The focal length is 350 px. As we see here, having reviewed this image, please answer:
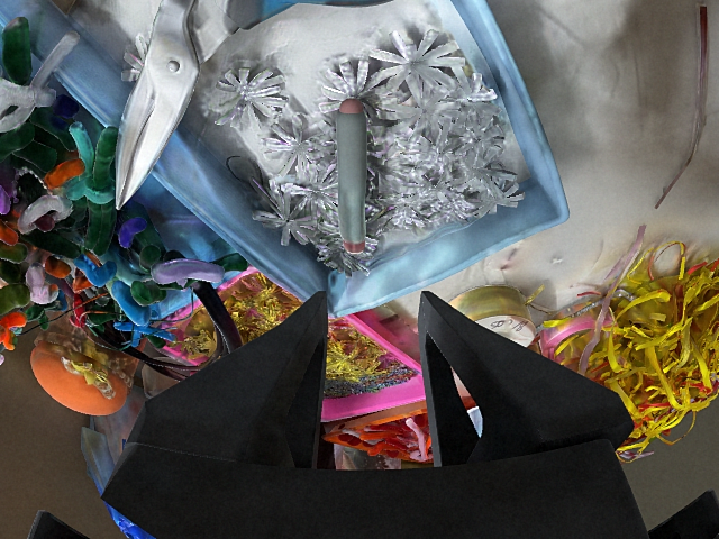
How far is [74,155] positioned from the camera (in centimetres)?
11.7

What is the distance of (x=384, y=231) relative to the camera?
0.619 feet

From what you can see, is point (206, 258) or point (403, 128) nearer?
point (403, 128)

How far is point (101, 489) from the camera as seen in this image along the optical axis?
19.2 centimetres

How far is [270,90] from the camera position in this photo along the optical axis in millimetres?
127

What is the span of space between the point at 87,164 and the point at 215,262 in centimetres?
8.2

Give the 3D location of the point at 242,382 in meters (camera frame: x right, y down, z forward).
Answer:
(-0.019, 0.018, 0.052)

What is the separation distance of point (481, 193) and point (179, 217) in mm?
163

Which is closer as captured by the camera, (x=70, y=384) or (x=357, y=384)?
(x=70, y=384)

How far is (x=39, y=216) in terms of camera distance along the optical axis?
0.351 feet

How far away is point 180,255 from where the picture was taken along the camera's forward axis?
0.171 metres

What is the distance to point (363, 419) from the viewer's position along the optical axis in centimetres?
41.0

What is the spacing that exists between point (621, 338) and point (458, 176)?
24.9 centimetres

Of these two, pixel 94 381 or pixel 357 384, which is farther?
pixel 357 384

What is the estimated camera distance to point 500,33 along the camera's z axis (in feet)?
0.282

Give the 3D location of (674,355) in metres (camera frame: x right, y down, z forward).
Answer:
(0.277, 0.075, 0.210)

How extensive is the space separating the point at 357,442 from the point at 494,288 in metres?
0.318
